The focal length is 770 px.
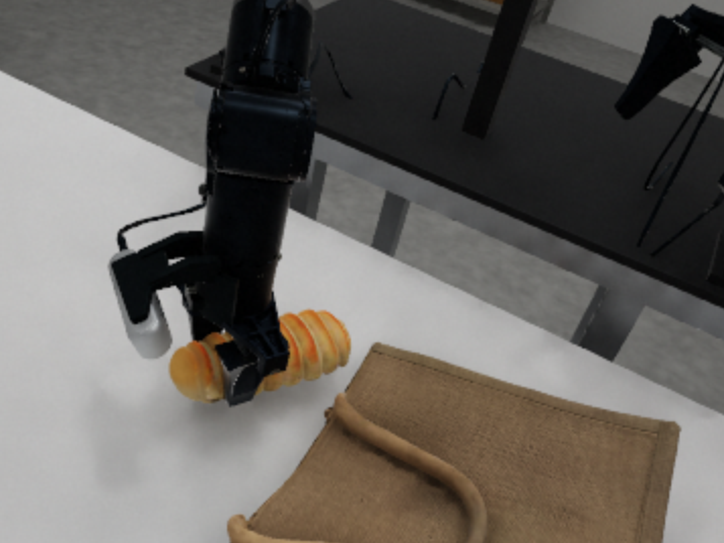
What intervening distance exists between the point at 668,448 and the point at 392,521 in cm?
23.5

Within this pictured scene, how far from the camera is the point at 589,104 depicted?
109.0cm

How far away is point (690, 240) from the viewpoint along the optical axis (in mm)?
846

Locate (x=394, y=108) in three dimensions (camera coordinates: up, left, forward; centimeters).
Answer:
(20.2, -3.9, 95.6)

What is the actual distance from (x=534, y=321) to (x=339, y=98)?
1.27 m

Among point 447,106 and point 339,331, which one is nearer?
point 339,331

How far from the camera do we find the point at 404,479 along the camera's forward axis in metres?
0.59

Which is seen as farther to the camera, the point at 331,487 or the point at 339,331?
the point at 339,331

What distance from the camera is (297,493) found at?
21.93 inches

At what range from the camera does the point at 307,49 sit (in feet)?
1.66

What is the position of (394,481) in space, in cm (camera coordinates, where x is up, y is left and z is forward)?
(-15.9, -2.4, 58.7)

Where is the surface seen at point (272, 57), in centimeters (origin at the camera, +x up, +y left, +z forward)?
(13.5, 5.6, 48.1)

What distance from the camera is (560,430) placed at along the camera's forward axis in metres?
0.65

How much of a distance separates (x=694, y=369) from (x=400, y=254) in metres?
0.82

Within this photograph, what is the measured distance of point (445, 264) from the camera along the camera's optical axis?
2195mm

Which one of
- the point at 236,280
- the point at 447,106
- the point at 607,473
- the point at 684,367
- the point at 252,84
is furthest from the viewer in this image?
the point at 684,367

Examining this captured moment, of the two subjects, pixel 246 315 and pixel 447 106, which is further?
pixel 447 106

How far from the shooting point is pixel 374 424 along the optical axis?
0.62 meters

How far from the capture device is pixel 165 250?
0.53m

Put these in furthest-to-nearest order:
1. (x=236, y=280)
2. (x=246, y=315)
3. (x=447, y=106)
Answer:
(x=447, y=106)
(x=246, y=315)
(x=236, y=280)

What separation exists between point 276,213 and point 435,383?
256mm

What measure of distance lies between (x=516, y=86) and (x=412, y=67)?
148 millimetres

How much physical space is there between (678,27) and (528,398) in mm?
318
